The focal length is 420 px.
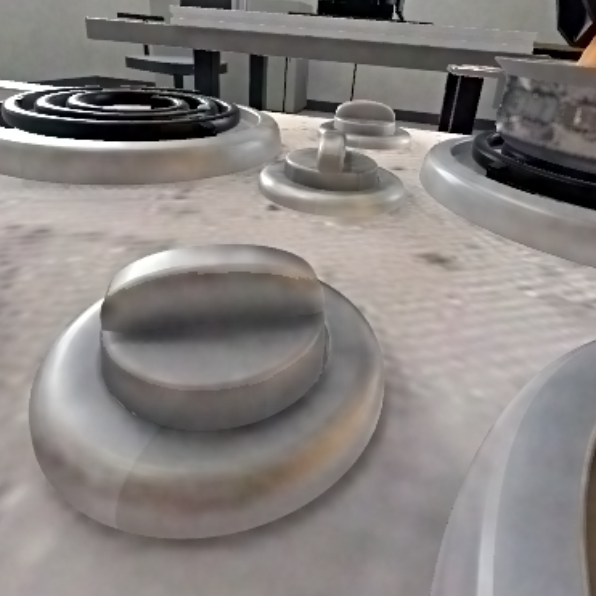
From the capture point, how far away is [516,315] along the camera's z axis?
92 millimetres

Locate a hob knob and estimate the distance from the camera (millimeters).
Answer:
(232,339), 64 millimeters

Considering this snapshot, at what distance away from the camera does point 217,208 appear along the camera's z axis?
0.130 metres

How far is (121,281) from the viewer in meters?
0.062

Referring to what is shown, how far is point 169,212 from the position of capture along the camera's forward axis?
125 millimetres

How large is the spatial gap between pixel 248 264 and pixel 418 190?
0.115m

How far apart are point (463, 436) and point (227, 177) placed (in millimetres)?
123

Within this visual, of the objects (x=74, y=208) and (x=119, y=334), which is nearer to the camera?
(x=119, y=334)

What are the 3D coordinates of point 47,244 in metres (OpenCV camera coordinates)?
(-0.062, -0.016, 0.105)

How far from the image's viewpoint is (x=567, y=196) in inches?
4.64

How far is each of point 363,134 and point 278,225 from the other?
0.118 m

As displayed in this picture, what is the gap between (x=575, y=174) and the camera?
0.124 metres

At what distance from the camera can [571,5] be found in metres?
0.129

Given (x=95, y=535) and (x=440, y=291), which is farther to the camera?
(x=440, y=291)

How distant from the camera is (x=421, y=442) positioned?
6.5cm

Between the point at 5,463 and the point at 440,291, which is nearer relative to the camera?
the point at 5,463

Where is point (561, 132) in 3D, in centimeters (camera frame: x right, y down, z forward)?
(8.2, -5.4, 11.7)

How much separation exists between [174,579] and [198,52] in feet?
2.576
